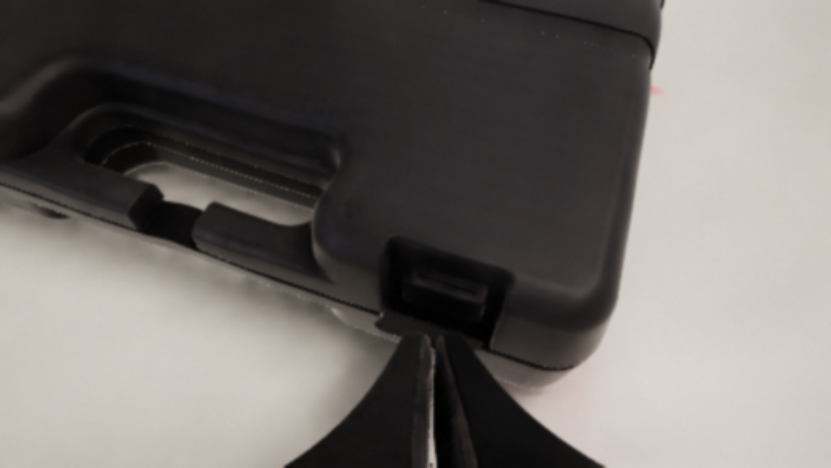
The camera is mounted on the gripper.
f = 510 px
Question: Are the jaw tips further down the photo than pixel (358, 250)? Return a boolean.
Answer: True.

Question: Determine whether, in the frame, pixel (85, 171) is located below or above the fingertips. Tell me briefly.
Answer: In the frame, pixel (85, 171) is above the fingertips.

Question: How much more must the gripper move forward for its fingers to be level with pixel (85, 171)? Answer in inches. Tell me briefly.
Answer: That'd be 2.3 inches.

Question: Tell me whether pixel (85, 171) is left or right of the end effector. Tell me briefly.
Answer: left

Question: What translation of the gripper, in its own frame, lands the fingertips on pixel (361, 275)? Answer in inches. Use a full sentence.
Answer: Move the gripper 0.7 inches left, 0.6 inches up and 0.8 inches forward.

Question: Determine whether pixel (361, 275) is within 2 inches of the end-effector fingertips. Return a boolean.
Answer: true

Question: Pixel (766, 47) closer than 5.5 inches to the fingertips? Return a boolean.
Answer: false

